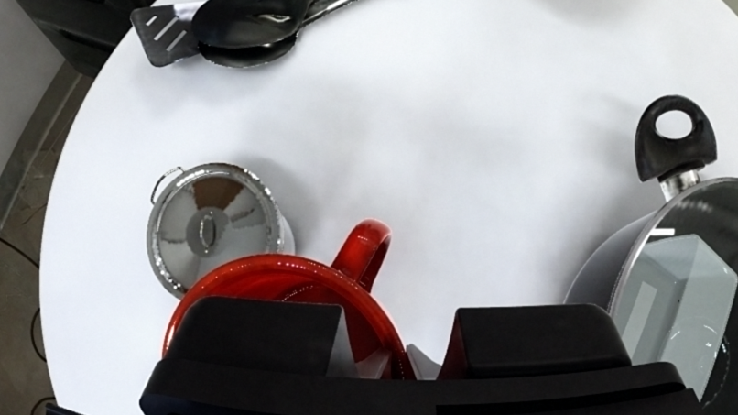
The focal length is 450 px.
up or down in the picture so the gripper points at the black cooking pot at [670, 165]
Up.
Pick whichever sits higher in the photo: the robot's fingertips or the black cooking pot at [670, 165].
The black cooking pot at [670, 165].
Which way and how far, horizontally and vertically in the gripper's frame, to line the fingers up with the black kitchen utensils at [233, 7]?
Left: 16.5 cm / up: 8.6 cm.
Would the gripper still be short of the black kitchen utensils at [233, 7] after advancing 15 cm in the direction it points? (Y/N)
Y.
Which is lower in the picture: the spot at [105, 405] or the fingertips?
The spot at [105, 405].
